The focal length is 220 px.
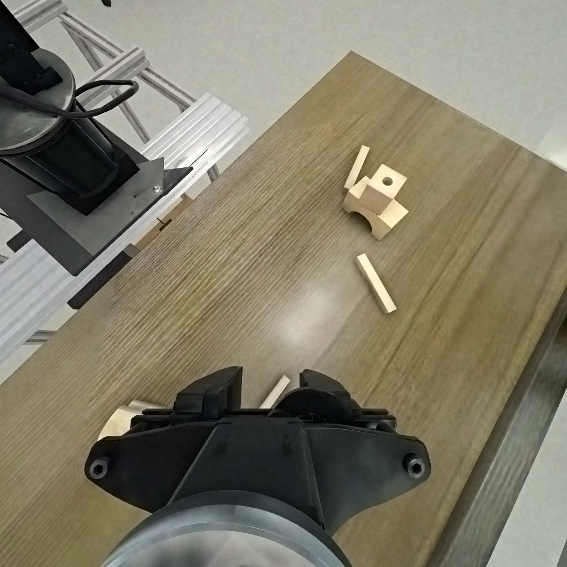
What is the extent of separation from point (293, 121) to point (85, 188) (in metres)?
0.27

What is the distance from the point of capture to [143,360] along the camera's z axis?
0.752 feet

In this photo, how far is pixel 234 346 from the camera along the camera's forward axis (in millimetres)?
234

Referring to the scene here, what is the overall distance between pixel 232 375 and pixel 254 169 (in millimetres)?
262

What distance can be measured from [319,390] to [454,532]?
26.2 centimetres

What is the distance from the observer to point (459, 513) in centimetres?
20.7

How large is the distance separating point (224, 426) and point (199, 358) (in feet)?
0.60

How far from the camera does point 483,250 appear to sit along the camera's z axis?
0.869 ft

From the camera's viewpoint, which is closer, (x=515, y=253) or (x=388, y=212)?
(x=388, y=212)

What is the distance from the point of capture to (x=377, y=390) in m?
0.23

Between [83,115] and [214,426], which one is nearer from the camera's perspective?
[214,426]

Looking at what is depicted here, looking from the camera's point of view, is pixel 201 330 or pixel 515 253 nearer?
pixel 201 330

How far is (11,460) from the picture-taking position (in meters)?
0.21

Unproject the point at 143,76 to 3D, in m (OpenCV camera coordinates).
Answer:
(-0.238, -0.351, 0.381)

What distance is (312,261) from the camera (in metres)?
0.26

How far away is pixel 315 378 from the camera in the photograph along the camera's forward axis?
0.11 metres

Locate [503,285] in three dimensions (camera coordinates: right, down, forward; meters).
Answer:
(0.249, 0.002, 0.255)

